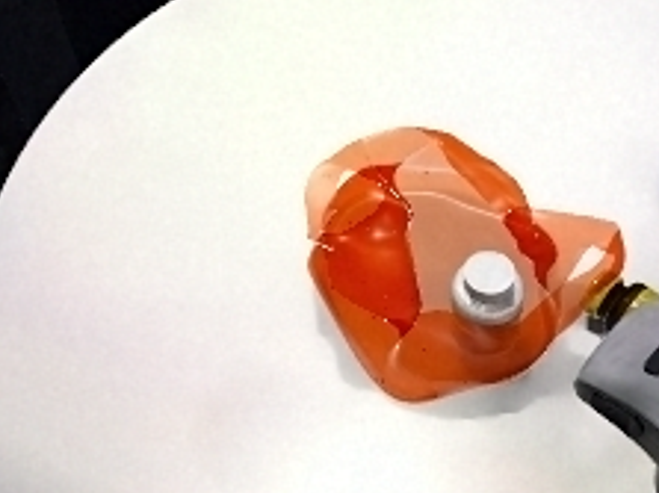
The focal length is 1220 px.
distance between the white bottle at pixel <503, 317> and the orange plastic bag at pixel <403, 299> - 0.08 m.
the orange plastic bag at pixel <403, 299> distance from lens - 0.99 m.
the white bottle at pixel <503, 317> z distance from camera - 0.99 m.
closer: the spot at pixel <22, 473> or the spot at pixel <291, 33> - The spot at pixel <22, 473>.
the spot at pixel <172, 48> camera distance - 1.26 m.
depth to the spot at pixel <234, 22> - 1.28 m.
